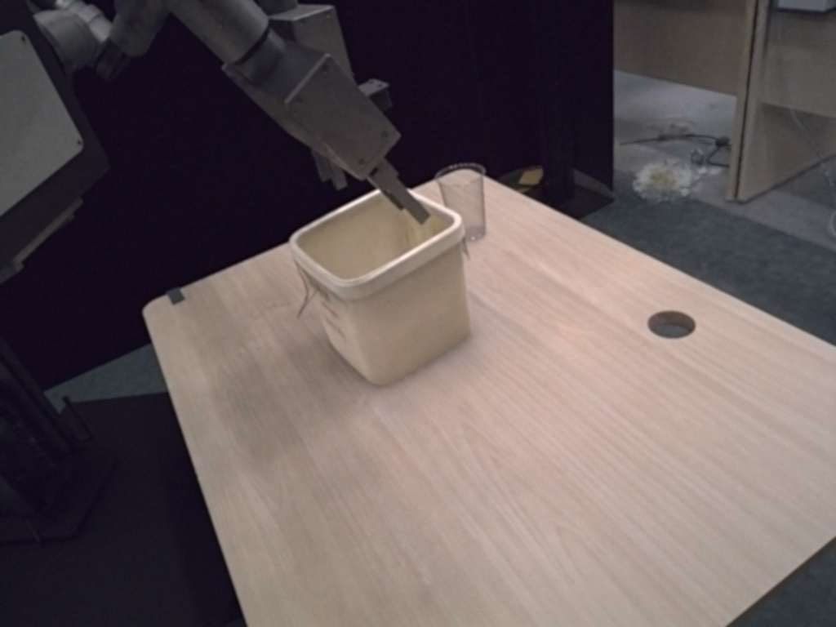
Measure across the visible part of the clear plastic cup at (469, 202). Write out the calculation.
Physical size ≈ 5.7 cm
Edges: (444, 203), (484, 202)
Size in the image = √((484 - 444)² + (203 - 202)²) = 40 px
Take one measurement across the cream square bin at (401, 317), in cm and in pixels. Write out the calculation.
Physical size ≈ 17.3 cm
Edges: (323, 323), (468, 304)
Size in the image = √((468 - 323)² + (323 - 304)²) = 146 px
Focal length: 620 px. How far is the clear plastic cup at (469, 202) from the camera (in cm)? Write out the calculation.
Distance from the camera = focal length × physical size / size in the image = 620 × 5.7 / 40 = 88.3 cm
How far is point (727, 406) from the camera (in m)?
0.578
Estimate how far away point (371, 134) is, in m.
0.427
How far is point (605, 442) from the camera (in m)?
0.572
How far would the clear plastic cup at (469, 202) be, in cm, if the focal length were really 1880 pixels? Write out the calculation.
Distance from the camera = focal length × physical size / size in the image = 1880 × 5.7 / 40 = 267.9 cm
